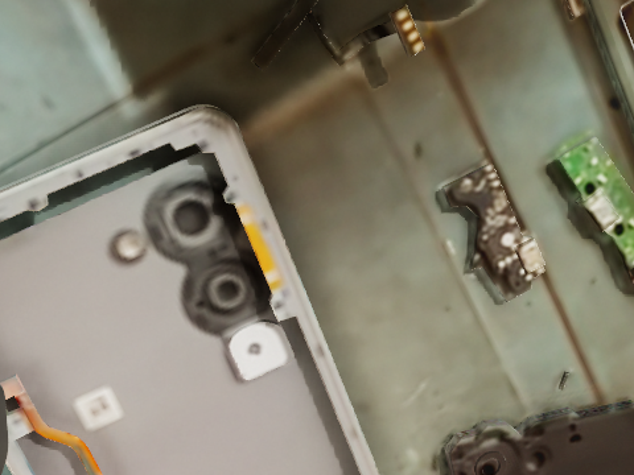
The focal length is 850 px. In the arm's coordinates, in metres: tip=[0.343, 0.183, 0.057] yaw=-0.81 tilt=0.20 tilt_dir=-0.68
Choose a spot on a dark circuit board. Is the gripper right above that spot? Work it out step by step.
Dark circuit board: pixel (485, 194)
Going straight down, the gripper lands at: (238, 249)
Offset right in the picture ~ 0.058 m
Offset up in the picture ~ 0.011 m
Picture right, in the arm's axes = (cos(yaw), sin(yaw)) = (cos(-0.81), sin(-0.81)) = (0.689, -0.724)
Picture up, in the arm's axes = (-sin(yaw), cos(yaw)) = (0.724, 0.689)
Move = offset right * picture right + offset up * picture up = 0.058 * (0.689, -0.724) + 0.011 * (0.724, 0.689) = (0.048, -0.034) m
New position = tip + move = (0.343, 0.183) + (0.048, -0.034) = (0.391, 0.149) m
Length of the move = sqrt(0.048**2 + (-0.034)**2) = 0.059 m
Lined up (within 0.02 m)? 0.059 >= 0.02, so no
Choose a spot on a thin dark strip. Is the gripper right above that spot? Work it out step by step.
Thin dark strip: pixel (304, 7)
Going straight down, the gripper lands at: (238, 249)
Offset right in the picture ~ 0.014 m
Offset up in the picture ~ 0.052 m
Picture right, in the arm's axes = (cos(yaw), sin(yaw)) = (cos(-0.81), sin(-0.81)) = (0.689, -0.724)
Picture up, in the arm's axes = (-sin(yaw), cos(yaw)) = (0.724, 0.689)
Move = offset right * picture right + offset up * picture up = 0.014 * (0.689, -0.724) + 0.052 * (0.724, 0.689) = (0.047, 0.026) m
New position = tip + move = (0.343, 0.183) + (0.047, 0.026) = (0.390, 0.209) m
Length of the move = sqrt(0.047**2 + 0.026**2) = 0.054 m
Lined up (within 0.02 m)? 0.054 >= 0.02, so no
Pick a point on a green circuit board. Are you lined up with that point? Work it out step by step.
Green circuit board: pixel (629, 232)
Going straight down, the gripper lands at: (238, 249)
Offset right in the picture ~ 0.098 m
Offset up in the picture ~ 0.000 m
Picture right, in the arm's axes = (cos(yaw), sin(yaw)) = (cos(-0.81), sin(-0.81)) = (0.689, -0.724)
Picture up, in the arm's axes = (-sin(yaw), cos(yaw)) = (0.724, 0.689)
Move = offset right * picture right + offset up * picture up = 0.098 * (0.689, -0.724) + 0.000 * (0.724, 0.689) = (0.068, -0.071) m
New position = tip + move = (0.343, 0.183) + (0.068, -0.071) = (0.411, 0.112) m
Length of the move = sqrt(0.068**2 + (-0.071)**2) = 0.098 m
Lined up (within 0.02 m)? 0.098 >= 0.02, so no
